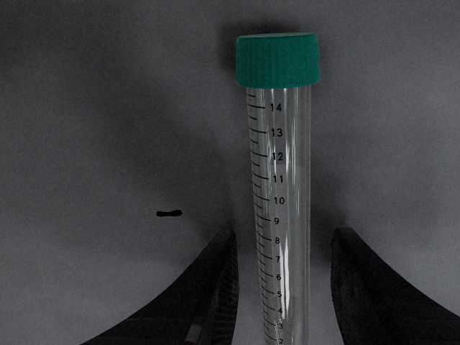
> In the wrist view, how should the gripper be shifted to sit in line with the surface at 66,31?
6.1 cm to the left; 6.7 cm up
> What is the separation between the fingertips and the surface at 26,8?
About 10.1 cm
> How far ahead of the fingertips, along the gripper's axis, is the surface at 66,31?
About 0.6 cm
